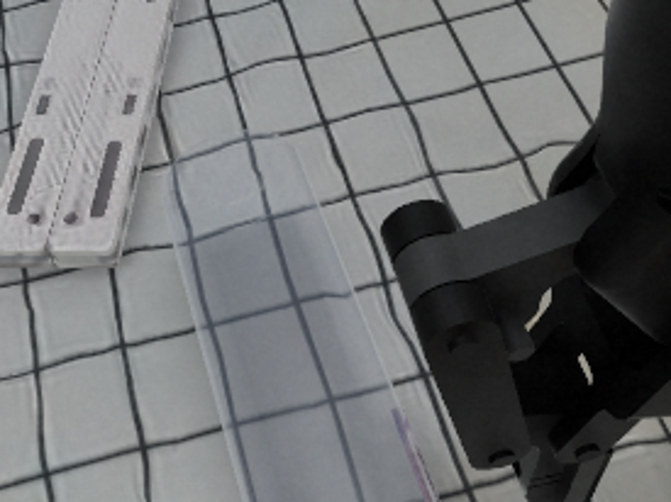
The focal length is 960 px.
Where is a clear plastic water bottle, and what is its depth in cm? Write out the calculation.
Location: (284, 374)
Edge pixels: (228, 448), (392, 385)
Size in the image = sqrt((392 - 228)^2 + (448 - 385)^2) = 176 px
Actual size ≈ 6.0 cm
Distance = focal length * actual size / size in the image = 960 * 6.0 / 176 = 32.7 cm
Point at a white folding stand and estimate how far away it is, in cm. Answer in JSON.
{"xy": [113, 113], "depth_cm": 46.5}
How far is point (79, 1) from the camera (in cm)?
51.8
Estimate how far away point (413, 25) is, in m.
0.49
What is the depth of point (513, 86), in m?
0.46
